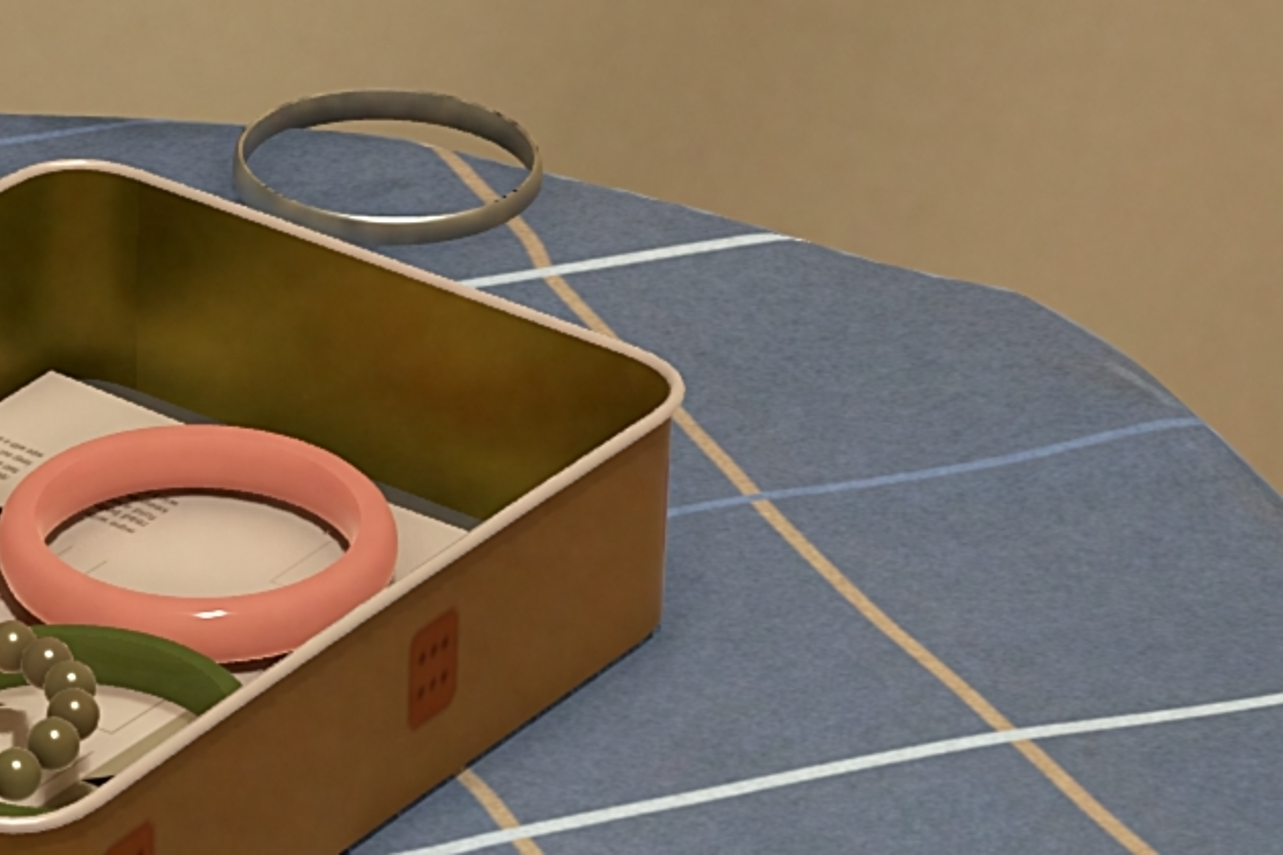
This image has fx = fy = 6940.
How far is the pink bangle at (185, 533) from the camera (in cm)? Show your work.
True size ~ 7.5 cm
Opposite edges: (10, 494), (389, 580)
Apparent size = sqrt((389 - 10)**2 + (580 - 494)**2) = 389 px
Depth = focal length * true size / apparent size = 6940 * 7.5 / 389 = 133.8 cm
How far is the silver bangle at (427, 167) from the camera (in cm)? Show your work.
True size ~ 6.5 cm
Opposite edges: (233, 167), (542, 167)
Apparent size = 542 - 233 = 309 px
Depth = focal length * true size / apparent size = 6940 * 6.5 / 309 = 146.0 cm
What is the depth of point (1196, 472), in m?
1.359
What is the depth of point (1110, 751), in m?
1.261
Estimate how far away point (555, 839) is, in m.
1.234
